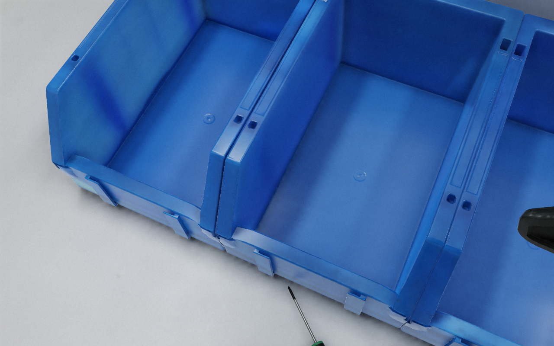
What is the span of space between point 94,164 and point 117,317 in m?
0.125

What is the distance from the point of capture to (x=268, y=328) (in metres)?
0.421

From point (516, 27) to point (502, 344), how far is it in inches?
9.07

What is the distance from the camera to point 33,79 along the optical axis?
1.801 ft

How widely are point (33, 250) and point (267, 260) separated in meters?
0.214

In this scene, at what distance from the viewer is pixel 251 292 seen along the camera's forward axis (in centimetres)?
43.5

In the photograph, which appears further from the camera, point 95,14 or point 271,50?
point 95,14

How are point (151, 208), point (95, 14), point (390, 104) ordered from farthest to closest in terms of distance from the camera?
point (95, 14), point (390, 104), point (151, 208)

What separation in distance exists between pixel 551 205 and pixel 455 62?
146 millimetres

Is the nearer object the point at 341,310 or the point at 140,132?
the point at 341,310

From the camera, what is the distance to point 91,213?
47.5 cm

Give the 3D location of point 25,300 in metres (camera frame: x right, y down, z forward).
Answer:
(-0.209, 0.106, 0.443)

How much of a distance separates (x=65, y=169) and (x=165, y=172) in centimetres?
8.6

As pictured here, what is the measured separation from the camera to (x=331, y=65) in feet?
1.637

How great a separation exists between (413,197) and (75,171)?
28.7 cm

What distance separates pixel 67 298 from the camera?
441mm

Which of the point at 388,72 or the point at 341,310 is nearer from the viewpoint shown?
the point at 341,310

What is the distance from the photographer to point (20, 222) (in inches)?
18.72

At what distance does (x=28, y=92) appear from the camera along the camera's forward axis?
0.542m

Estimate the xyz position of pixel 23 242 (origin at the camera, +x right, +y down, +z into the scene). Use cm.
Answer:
(-22.2, 6.1, 46.7)

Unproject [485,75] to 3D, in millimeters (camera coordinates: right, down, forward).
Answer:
(150, -71, 383)

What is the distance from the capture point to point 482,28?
0.421 metres

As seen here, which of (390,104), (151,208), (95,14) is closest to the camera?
(151,208)
